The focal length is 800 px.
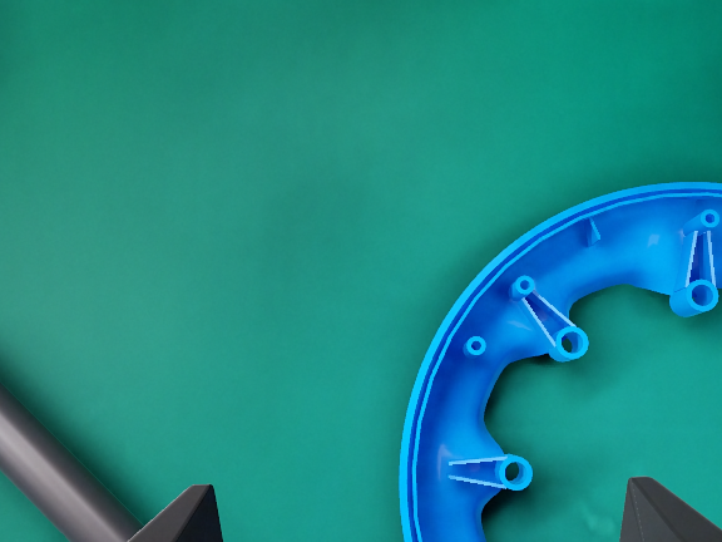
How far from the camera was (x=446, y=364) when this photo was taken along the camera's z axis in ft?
0.659

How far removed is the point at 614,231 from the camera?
206 mm

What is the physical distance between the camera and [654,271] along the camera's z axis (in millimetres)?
209

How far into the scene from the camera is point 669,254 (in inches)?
8.11

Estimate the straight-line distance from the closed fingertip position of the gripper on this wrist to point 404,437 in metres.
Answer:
0.079

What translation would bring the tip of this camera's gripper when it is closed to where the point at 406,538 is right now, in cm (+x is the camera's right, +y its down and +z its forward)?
(0.3, 2.8, 7.5)

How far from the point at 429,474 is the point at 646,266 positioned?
0.078m

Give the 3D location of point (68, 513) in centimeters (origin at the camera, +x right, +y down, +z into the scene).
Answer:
(-7.2, 6.0, 19.8)

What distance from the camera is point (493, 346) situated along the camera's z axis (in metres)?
0.206

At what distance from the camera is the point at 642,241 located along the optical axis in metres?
0.208

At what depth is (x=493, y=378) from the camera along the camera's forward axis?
0.210 metres

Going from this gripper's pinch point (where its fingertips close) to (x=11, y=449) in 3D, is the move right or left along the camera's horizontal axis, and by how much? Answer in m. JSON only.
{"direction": "left", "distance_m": 0.095}

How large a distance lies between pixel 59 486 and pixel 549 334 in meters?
0.128

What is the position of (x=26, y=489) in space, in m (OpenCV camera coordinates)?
(-0.083, 0.054, 0.201)

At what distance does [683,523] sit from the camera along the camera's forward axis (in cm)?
9.0

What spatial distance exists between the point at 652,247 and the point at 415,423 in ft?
0.252

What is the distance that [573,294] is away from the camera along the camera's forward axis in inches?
8.34

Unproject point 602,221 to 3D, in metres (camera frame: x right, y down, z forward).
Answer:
(0.062, -0.013, 0.205)

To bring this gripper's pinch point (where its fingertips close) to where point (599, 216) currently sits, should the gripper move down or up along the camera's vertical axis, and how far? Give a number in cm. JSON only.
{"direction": "up", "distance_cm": 4.8}

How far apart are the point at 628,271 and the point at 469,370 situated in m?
0.051

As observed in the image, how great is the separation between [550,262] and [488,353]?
0.028 meters
